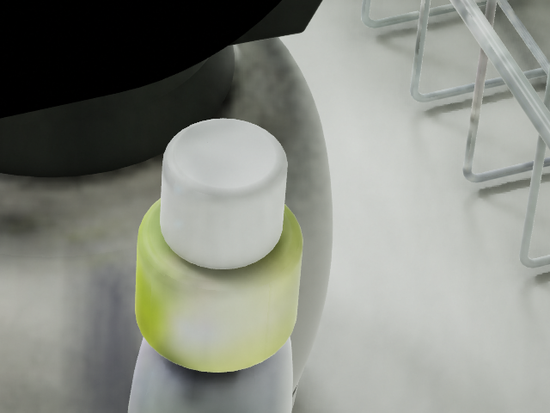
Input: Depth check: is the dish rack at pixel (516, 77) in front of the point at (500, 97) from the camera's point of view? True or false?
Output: true
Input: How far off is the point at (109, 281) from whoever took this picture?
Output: 71 cm
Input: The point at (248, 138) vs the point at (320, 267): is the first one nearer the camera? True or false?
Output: true
